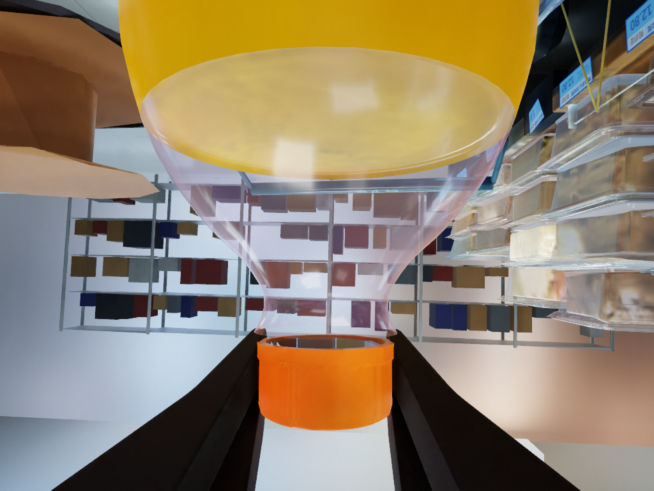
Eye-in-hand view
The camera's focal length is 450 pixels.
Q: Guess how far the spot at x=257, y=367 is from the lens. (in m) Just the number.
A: 0.100
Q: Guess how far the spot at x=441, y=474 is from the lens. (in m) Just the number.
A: 0.064
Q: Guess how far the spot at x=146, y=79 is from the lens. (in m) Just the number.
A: 0.084
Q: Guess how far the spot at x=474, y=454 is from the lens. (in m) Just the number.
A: 0.062
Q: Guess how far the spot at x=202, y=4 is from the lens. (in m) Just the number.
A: 0.071
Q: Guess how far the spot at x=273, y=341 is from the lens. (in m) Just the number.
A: 0.111
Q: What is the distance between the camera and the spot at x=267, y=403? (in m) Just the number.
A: 0.095
